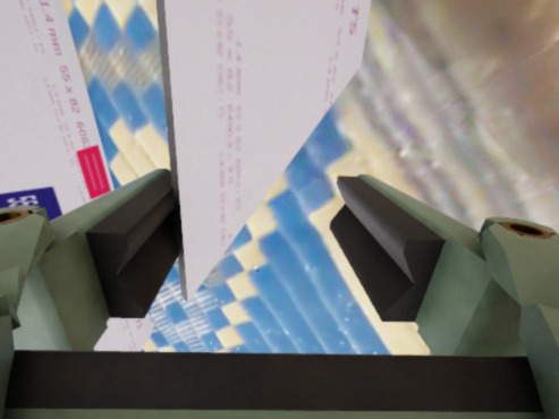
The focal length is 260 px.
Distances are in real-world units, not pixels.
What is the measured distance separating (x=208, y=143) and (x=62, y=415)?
0.066 meters

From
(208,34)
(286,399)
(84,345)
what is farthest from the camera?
(208,34)

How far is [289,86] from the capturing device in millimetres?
89

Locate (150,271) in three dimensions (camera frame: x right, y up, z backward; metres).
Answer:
(-0.033, -0.015, -0.061)

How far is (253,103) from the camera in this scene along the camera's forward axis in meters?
0.081

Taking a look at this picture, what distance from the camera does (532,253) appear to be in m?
0.037

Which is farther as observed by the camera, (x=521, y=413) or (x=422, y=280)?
(x=422, y=280)

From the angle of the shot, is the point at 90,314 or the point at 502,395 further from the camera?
the point at 90,314

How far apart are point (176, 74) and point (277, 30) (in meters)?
0.036

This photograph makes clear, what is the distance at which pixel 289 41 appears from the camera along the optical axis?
0.085m

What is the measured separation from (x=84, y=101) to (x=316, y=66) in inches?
6.43

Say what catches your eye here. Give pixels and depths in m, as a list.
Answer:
- aluminium profile [256,77]: 0.080 m

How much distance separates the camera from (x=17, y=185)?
5.84 inches

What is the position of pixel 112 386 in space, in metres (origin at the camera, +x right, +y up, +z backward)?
(-0.014, -0.015, -0.020)

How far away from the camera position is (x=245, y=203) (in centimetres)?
8.8

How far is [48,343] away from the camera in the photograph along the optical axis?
3.9cm

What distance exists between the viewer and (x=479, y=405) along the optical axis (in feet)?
0.069

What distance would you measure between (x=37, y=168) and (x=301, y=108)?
17.2cm
